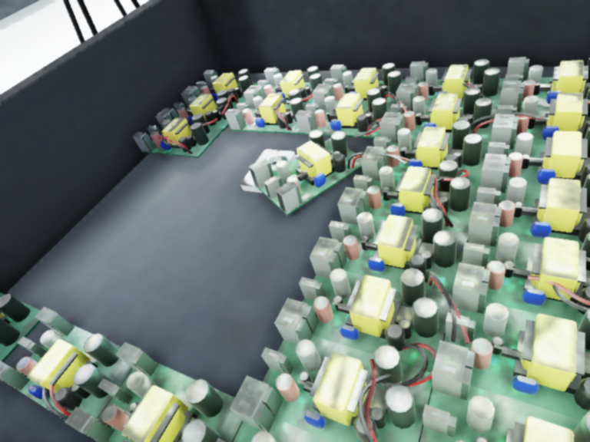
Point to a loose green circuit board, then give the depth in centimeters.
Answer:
(296,186), 19.9 centimeters

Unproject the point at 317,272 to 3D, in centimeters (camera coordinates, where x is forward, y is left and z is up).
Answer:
(17.2, -1.0, -2.2)

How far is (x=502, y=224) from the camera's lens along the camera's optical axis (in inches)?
6.53

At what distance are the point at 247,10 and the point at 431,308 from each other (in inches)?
11.04

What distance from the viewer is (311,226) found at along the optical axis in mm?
198

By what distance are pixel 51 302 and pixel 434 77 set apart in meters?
0.256

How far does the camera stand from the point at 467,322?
131 mm

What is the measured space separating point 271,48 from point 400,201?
0.696 ft

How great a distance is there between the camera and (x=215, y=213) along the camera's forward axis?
0.225m

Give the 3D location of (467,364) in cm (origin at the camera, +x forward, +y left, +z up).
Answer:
(12.1, -5.3, -4.4)

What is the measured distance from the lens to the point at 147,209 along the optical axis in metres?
0.245

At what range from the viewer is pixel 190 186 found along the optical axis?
9.84 inches

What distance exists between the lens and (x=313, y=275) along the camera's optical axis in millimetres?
177

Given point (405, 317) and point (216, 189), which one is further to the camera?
point (216, 189)

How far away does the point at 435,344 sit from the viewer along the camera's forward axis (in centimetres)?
14.0

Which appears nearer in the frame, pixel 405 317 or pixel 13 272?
pixel 405 317

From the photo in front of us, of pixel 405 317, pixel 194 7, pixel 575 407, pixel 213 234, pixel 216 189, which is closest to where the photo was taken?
pixel 575 407

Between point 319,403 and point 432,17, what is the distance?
9.55 inches
